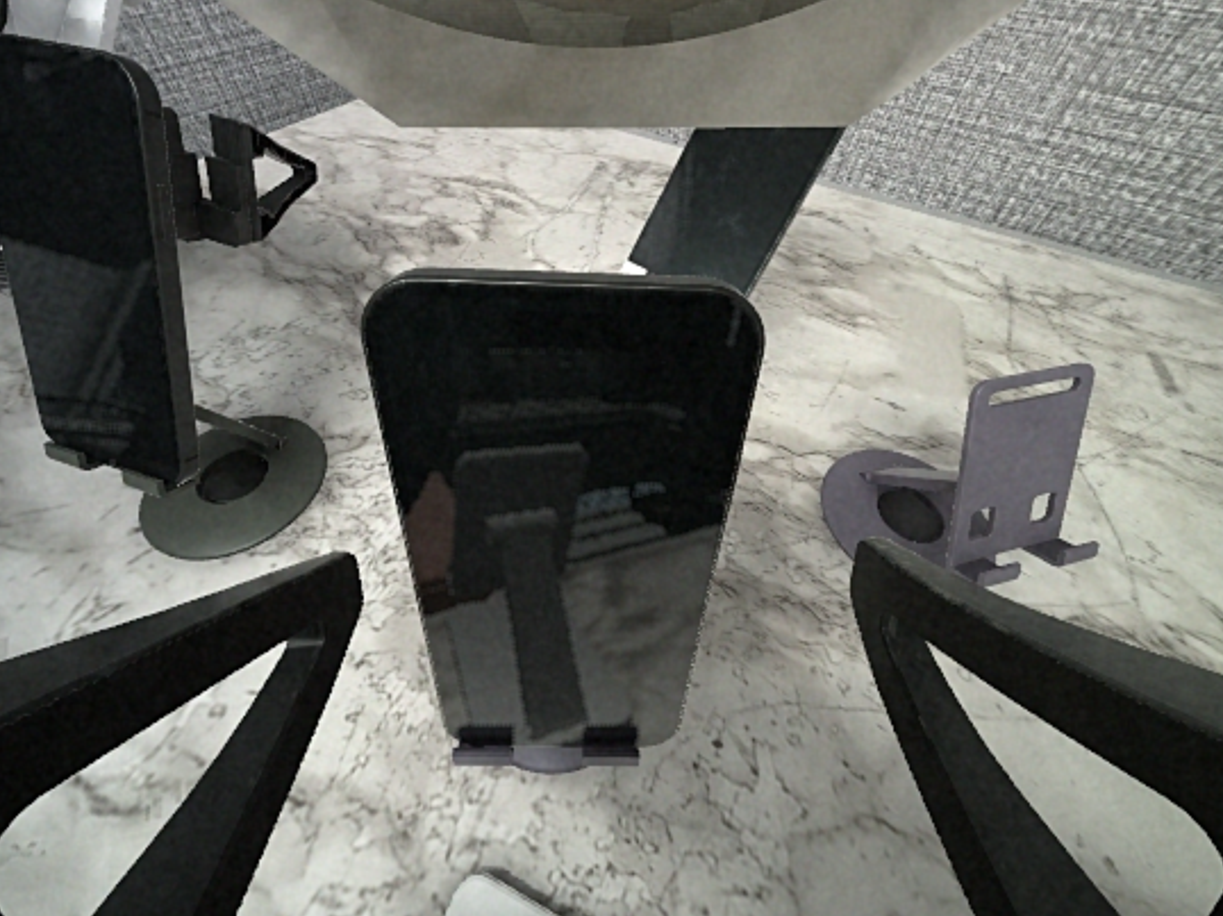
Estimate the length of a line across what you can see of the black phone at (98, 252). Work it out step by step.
True size ~ 14.3 cm
Opposite edges: (51, 41), (149, 474)
Apparent size = sqrt((149 - 51)**2 + (474 - 41)**2) = 444 px
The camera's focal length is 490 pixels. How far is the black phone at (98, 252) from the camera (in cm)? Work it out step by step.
Depth = focal length * true size / apparent size = 490 * 14.3 / 444 = 15.8 cm
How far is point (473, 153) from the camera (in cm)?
51.9
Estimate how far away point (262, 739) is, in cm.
7.6
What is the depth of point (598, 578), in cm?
11.6
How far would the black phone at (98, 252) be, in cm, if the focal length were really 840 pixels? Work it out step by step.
Depth = focal length * true size / apparent size = 840 * 14.3 / 444 = 27.1 cm
